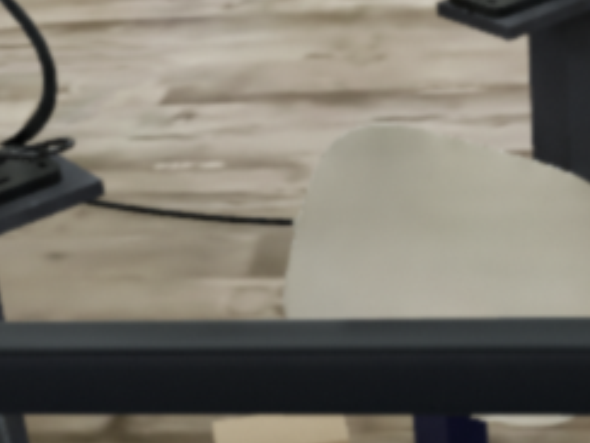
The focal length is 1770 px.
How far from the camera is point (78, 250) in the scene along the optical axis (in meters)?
2.016

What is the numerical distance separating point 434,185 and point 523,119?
101.1cm

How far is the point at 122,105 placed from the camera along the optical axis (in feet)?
7.822

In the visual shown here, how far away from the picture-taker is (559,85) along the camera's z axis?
1.590 meters

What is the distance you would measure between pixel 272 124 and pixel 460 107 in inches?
9.60

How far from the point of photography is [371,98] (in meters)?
2.327

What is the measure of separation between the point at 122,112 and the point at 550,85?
89.0cm

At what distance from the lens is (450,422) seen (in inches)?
60.10

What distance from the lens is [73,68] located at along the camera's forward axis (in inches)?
99.21

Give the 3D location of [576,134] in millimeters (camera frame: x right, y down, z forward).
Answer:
(257, -79, 1608)

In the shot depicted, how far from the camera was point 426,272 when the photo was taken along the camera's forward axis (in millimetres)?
1215

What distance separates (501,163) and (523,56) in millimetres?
1184

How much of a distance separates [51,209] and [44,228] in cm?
81.1

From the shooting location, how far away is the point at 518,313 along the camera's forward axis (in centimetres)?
121.8

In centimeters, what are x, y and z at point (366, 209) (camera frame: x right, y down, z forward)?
(4.9, -0.8, 122.1)

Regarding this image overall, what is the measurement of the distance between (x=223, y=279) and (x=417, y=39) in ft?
2.307

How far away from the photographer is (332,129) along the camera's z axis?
2.248 m

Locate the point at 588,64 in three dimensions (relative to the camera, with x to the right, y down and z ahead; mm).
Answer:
(265, -142, 1588)
